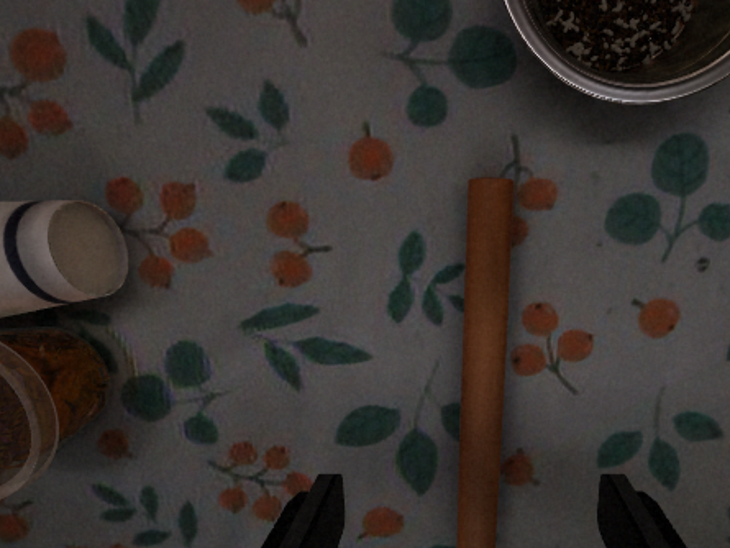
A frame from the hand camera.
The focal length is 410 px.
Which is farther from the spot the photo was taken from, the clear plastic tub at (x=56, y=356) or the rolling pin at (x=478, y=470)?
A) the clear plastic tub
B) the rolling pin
A
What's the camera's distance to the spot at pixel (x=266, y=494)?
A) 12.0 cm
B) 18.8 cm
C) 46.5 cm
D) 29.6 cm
D
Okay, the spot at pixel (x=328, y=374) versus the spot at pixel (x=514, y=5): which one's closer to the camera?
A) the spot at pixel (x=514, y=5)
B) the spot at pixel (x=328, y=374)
A
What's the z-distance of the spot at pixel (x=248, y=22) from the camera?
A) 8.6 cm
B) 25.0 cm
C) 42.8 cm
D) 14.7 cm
B
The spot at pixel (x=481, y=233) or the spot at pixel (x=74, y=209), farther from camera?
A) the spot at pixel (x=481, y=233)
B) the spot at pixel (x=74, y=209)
B
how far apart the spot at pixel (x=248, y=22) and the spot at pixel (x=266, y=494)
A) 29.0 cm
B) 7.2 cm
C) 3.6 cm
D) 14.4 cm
A
